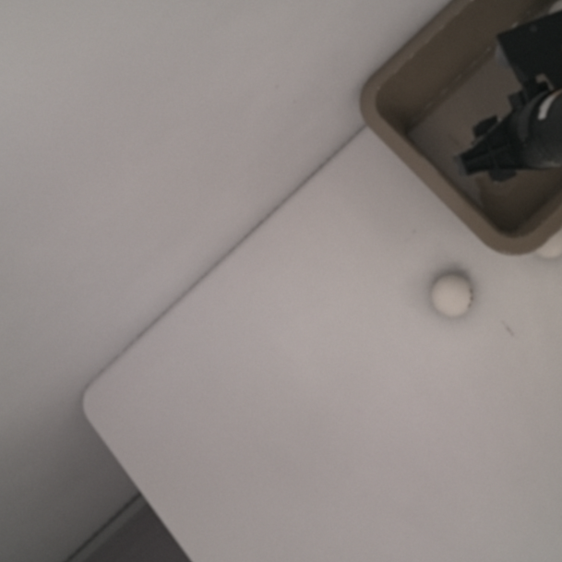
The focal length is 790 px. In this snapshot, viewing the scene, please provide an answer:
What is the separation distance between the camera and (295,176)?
0.82 meters

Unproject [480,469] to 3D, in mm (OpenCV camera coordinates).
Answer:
(194, 182, 769)

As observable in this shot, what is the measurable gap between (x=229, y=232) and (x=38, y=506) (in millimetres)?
570

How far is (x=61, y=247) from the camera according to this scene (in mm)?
605

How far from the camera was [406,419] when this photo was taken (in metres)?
0.79

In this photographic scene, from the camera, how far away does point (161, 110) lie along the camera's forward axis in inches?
21.45

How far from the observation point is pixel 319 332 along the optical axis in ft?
2.70

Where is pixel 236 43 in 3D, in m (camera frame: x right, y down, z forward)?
(-0.031, -0.167, 0.542)

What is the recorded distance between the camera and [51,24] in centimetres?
40.8

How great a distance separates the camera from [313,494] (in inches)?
31.80

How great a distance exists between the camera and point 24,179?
0.50 metres

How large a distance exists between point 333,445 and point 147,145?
1.266ft

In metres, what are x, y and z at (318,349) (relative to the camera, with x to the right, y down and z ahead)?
(0.040, 0.070, 0.822)

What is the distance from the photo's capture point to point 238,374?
0.84 metres
